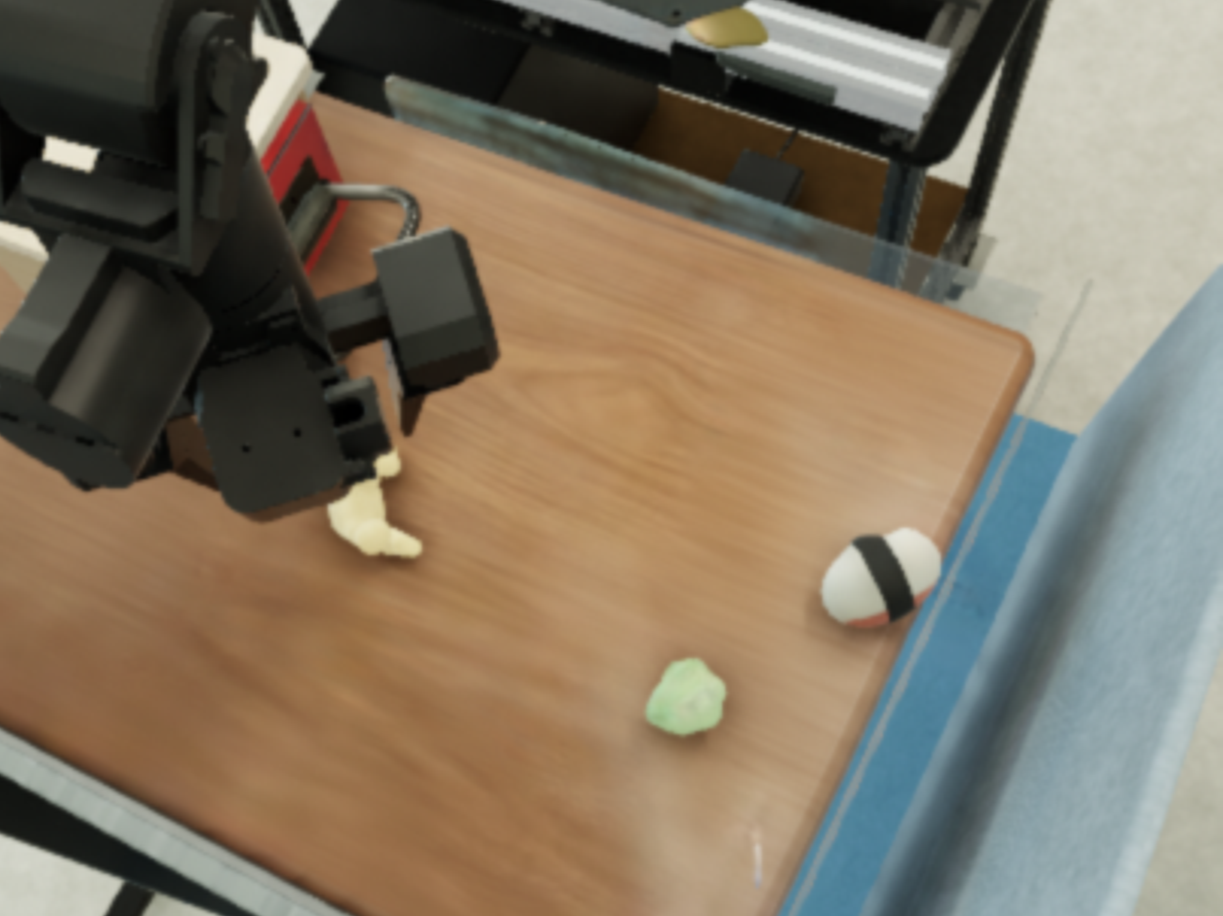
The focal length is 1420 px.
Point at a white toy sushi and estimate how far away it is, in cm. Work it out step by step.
Pixel: (863, 577)
Edges: (837, 620), (922, 535)
Size in the image = √((922 - 837)² + (620 - 535)²) = 120 px
Real size ≈ 5.3 cm
Depth = focal length × real size / size in the image = 1420 × 5.3 / 120 = 62.7 cm
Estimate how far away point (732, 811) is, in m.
0.659
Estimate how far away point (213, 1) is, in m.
0.419
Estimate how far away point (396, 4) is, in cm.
107.1
